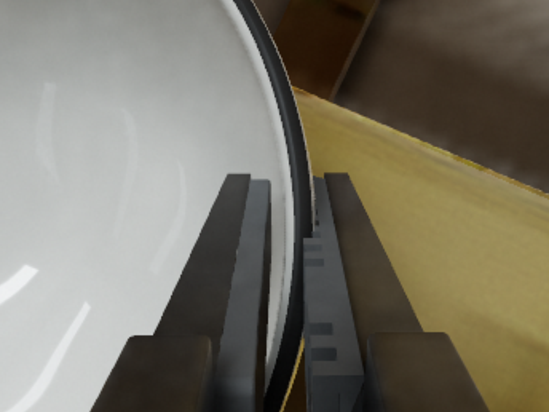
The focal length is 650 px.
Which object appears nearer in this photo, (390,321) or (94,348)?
(390,321)

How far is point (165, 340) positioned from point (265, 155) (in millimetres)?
63

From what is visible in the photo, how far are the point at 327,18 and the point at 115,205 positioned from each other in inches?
5.34

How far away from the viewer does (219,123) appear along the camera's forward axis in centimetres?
11.9

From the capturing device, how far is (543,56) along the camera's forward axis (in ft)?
0.734

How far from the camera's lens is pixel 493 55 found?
0.229 metres

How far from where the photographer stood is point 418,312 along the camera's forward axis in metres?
0.143

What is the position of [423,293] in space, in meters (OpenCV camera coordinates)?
(0.034, 0.020, 0.144)

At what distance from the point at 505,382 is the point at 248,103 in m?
0.083

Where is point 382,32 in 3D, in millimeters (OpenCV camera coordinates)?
(40, -63, 243)

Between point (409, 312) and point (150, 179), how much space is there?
0.087 meters

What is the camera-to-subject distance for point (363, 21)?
238mm

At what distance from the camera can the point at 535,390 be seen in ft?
0.437

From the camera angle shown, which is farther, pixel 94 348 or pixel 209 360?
pixel 94 348

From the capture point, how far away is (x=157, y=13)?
0.369ft

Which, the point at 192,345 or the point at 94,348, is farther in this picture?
the point at 94,348

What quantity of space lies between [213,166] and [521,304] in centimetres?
7.3

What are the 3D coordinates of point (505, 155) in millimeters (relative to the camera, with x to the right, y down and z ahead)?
(79, -17, 221)

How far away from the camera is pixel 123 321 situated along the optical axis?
0.133m

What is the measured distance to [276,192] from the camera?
0.102m

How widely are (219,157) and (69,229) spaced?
4.1cm
